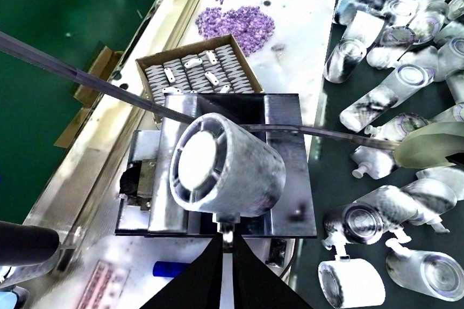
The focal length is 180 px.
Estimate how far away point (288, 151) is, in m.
0.148
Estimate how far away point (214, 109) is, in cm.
18.6
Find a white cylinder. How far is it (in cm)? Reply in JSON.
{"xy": [409, 79], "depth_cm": 30.4}
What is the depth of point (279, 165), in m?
0.113
